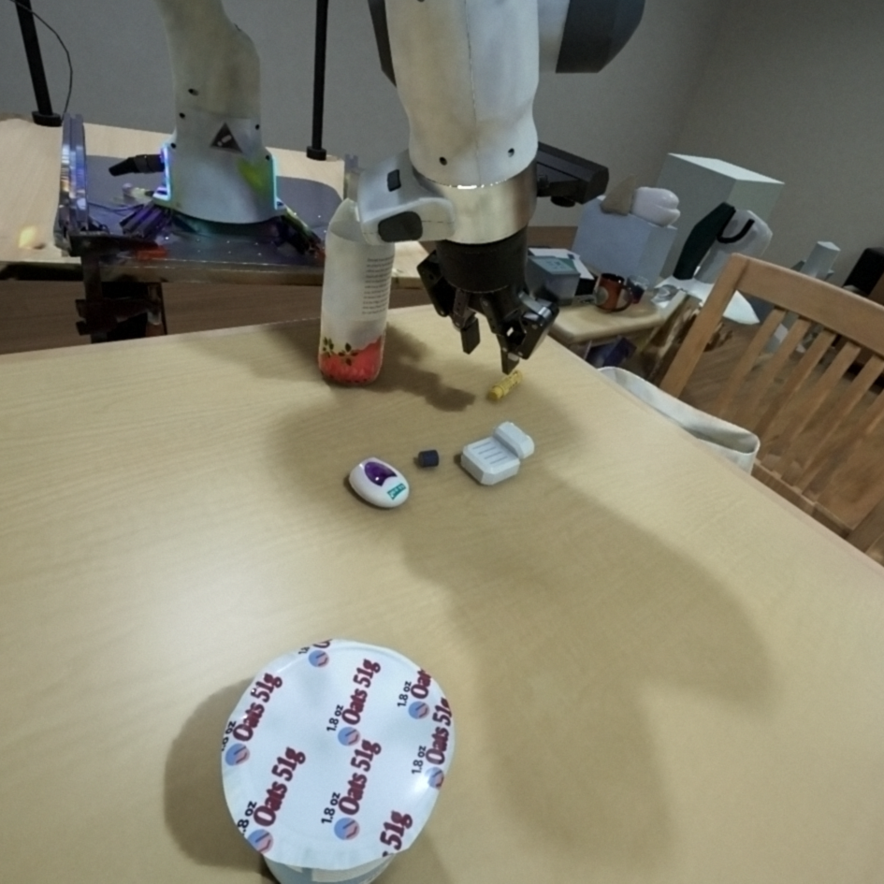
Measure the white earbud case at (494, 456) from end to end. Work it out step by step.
Real span ≈ 6.4 cm
Endpoints: (470, 472), (528, 436)
Span in pixels = √((528 - 470)² + (472 - 436)²) = 68 px
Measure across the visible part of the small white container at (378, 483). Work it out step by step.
Real span ≈ 4.8 cm
Endpoints: (359, 464), (399, 504)
Span in pixels = √((399 - 359)² + (504 - 464)²) = 57 px
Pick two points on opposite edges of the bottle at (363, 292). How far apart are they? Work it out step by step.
Real span ≈ 6.4 cm
Endpoints: (322, 290), (388, 294)
Span in pixels = √((388 - 322)² + (294 - 290)²) = 66 px
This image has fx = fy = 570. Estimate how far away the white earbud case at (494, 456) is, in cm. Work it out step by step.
Distance = focal length × real span / span in pixels = 570 × 6.4 / 68 = 53.6 cm
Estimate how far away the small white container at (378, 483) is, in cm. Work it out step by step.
Distance = focal length × real span / span in pixels = 570 × 4.8 / 57 = 48.0 cm
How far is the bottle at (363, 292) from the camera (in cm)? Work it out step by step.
Distance = focal length × real span / span in pixels = 570 × 6.4 / 66 = 55.3 cm
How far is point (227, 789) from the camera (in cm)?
21.7
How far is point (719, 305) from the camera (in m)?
1.07
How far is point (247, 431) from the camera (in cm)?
50.9
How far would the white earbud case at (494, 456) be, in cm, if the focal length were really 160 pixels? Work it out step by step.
Distance = focal length × real span / span in pixels = 160 × 6.4 / 68 = 15.1 cm
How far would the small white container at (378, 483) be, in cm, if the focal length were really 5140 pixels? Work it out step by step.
Distance = focal length × real span / span in pixels = 5140 × 4.8 / 57 = 432.8 cm
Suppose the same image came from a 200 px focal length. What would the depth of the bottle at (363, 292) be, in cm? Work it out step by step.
Distance = focal length × real span / span in pixels = 200 × 6.4 / 66 = 19.4 cm
